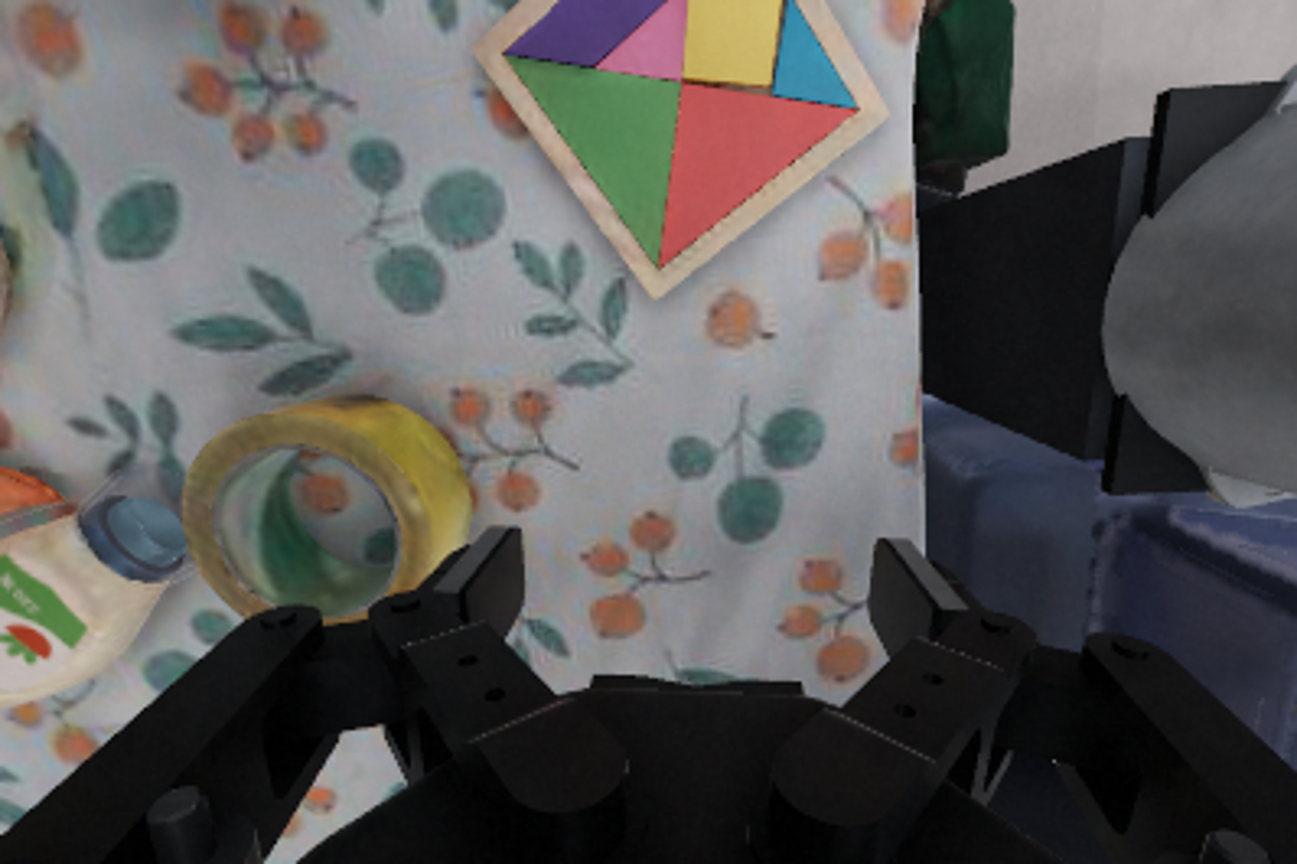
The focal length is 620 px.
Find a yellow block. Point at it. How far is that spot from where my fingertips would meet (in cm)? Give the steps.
Where the fingertips would meet: at (696, 560), depth ≈ 15.7 cm
Yellow block: at (721, 47), depth ≈ 23.9 cm
Ahead = object depth − fingertip depth = 23.9 − 15.7 = 8.2 cm
Right of the fingertips ≈ 1.2 cm
Down from the fingertips ≈ -18.8 cm
Total distance = √(ahead² + right² + down²) = √(8.2² + 1.2² + (-18.8)²) = 20.5 cm
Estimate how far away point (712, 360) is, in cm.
28.3
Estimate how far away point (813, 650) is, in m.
0.325
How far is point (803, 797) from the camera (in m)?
0.058
